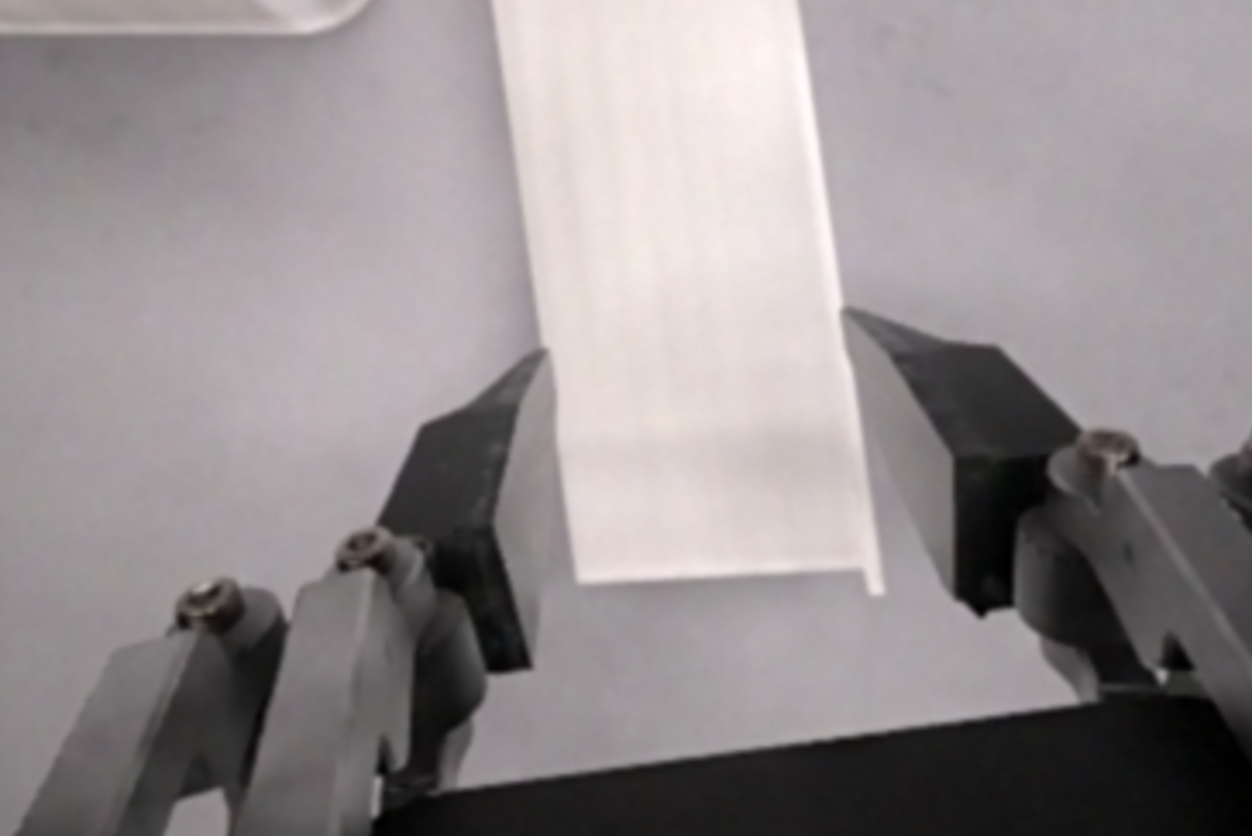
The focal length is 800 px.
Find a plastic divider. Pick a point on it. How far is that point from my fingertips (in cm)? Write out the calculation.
Where the fingertips would meet: at (696, 345), depth ≈ 14.2 cm
Plastic divider: at (703, 414), depth ≈ 14.0 cm
Forward = object depth - fingertip depth = 14.0 - 14.2 = -0.2 cm
Right of the fingertips ≈ 0.1 cm
Down from the fingertips ≈ 1.2 cm
Straight-line distance = sqrt(forward^2 + right^2 + down^2) = sqrt((-0.2)^2 + 0.1^2 + 1.2^2) = 1.2 cm
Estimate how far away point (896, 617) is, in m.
0.164
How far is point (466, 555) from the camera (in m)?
0.083
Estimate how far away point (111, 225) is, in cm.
16.3
